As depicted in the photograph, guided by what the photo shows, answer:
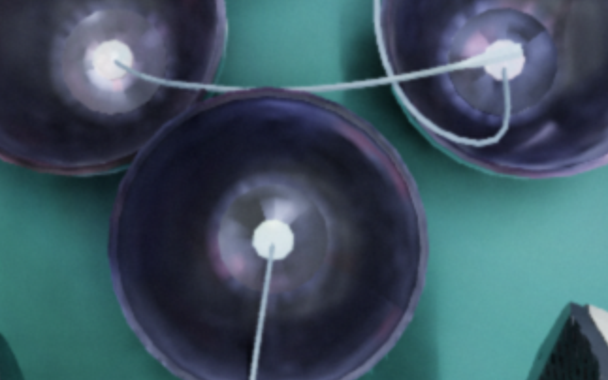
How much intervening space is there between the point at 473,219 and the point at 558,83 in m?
0.047

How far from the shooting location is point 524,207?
0.533 ft

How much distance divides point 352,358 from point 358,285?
0.023 meters

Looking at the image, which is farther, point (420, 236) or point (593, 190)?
point (593, 190)

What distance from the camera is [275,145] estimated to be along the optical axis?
0.497ft

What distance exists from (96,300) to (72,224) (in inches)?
0.97

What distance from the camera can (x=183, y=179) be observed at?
0.148 meters

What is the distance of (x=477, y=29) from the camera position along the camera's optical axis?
0.542 ft

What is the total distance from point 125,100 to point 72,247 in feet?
0.158

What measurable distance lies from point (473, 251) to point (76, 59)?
13.4 centimetres

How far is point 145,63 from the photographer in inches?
6.61

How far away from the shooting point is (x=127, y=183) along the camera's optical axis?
129 millimetres

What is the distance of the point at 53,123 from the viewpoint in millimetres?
162

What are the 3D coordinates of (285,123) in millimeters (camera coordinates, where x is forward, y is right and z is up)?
(145, -5, 17)

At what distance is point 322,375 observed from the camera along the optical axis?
13.7cm

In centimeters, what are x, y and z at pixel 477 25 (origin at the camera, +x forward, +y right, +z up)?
(16.5, 5.2, 4.8)

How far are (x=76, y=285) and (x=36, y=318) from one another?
0.053ft

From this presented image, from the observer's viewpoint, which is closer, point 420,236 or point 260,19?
point 420,236

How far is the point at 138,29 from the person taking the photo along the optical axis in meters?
0.170

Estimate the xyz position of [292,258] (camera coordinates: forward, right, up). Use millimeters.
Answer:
(157, -3, -21)
